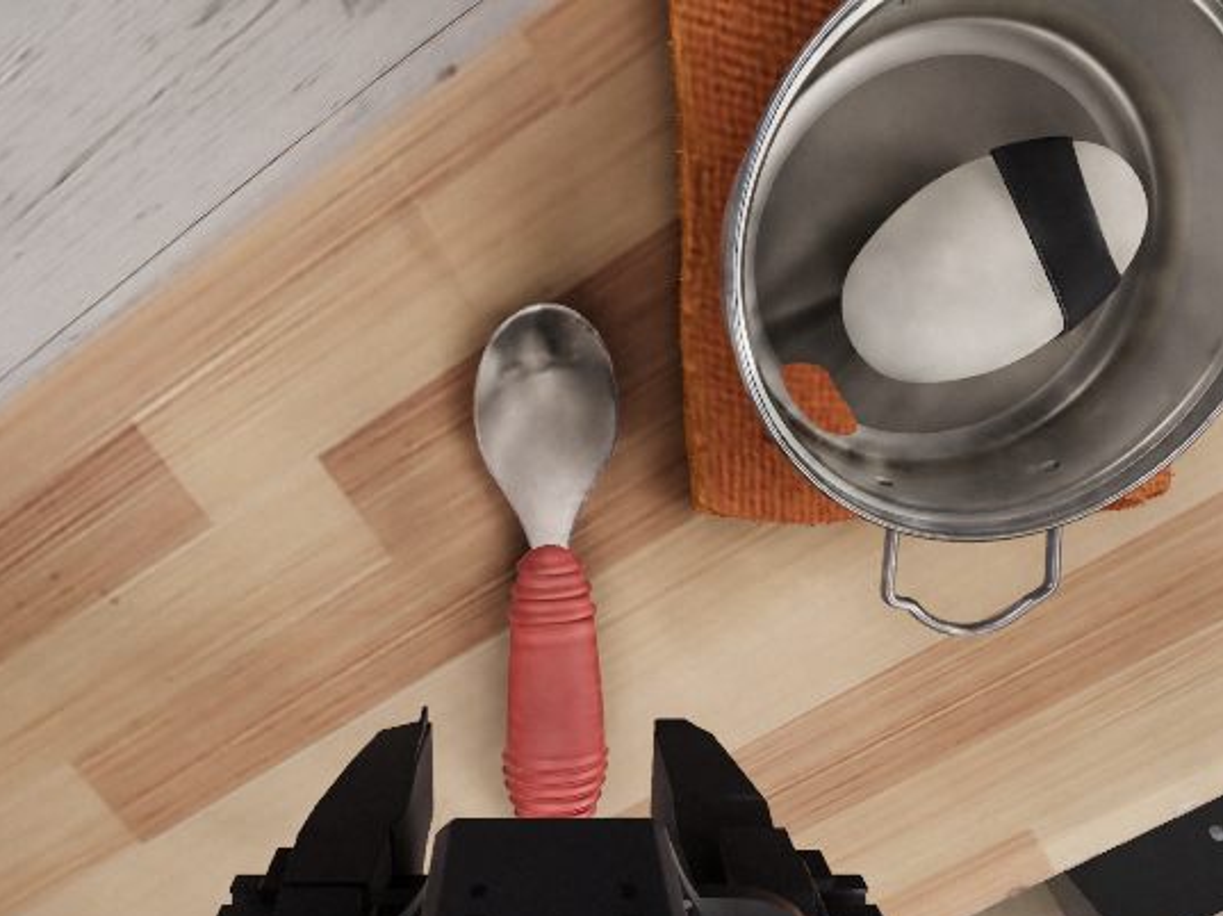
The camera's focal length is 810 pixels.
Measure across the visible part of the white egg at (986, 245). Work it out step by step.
Physical size ~ 3.5 cm
Edge pixels: (947, 173), (1041, 345)
Apparent size = sqrt((1041 - 947)**2 + (345 - 173)**2) = 196 px
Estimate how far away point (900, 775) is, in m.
0.211
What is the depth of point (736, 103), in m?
0.163
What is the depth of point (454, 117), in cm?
17.1
